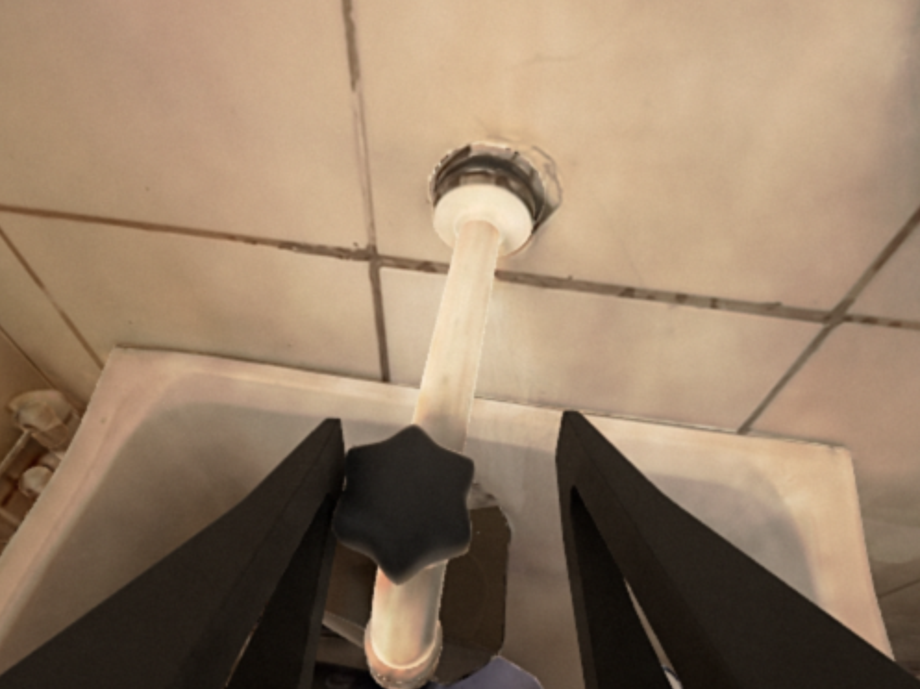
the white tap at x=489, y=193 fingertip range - 12.3 centimeters
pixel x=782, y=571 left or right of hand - right
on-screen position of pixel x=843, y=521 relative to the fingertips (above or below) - below
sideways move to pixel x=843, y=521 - right: 21.9 centimeters
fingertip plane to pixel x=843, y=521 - 11.2 centimeters
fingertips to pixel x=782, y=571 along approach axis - 10.7 centimeters
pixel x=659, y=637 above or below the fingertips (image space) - below
